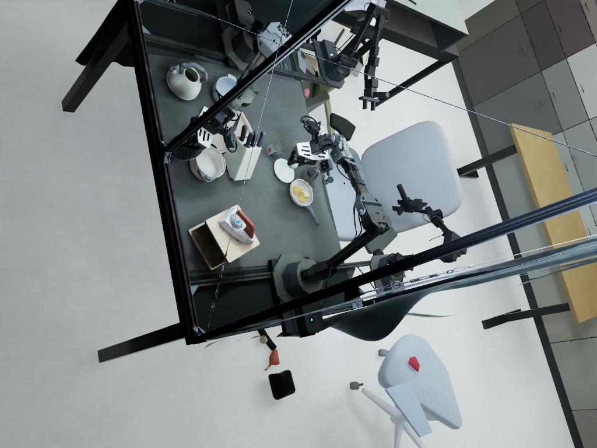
How distant is the white frying pan at <305, 186> from the wooden box at <214, 246>? Use feet. Format: JSON
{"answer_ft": 2}
Depth-wise, which is further back, the toy kettle at <181, 76> or the white frying pan at <305, 186>? Format: JSON
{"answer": "white frying pan"}
I need to know which of the white plate at <279, 166> and the wooden box at <214, 246> is farther from the camera. Format: JSON
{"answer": "white plate"}
I'm checking: the surface at <312, 319> further than 10 feet from the camera? Format: JSON
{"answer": false}
Depth of the surface at <213, 235> from the viewer? Use feet. Format: JSON
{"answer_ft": 5}
Tell me how far it is between the white plate at <279, 166> and the surface at <213, 235>. Use feet. Format: JSON
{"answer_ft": 2}
Please determine how far apart the surface at <168, 123> and the surface at <312, 319> are. Use feet. Format: JSON
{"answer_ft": 3}
